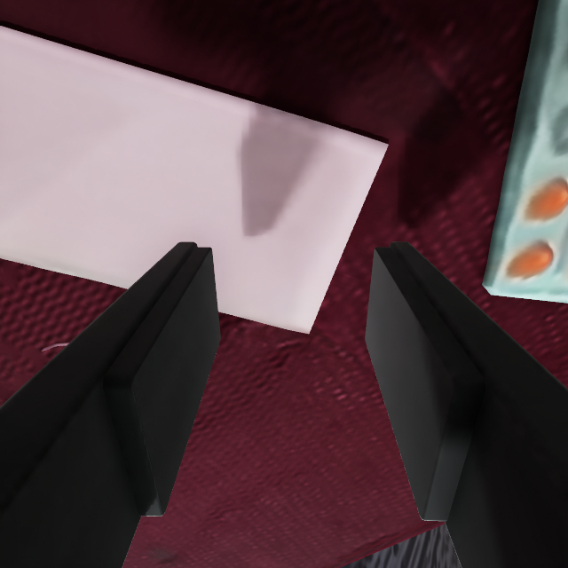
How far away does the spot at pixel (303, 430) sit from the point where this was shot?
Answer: 13.8 centimeters
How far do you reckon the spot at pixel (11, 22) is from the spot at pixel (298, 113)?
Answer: 6.7 centimeters
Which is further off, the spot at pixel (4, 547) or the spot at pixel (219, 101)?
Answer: The spot at pixel (219, 101)
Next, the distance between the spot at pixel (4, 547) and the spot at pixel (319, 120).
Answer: 9.1 centimeters
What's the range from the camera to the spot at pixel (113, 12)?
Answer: 8.0 centimeters
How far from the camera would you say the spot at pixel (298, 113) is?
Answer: 8.9 centimeters
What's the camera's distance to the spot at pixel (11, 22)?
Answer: 8.1 centimeters
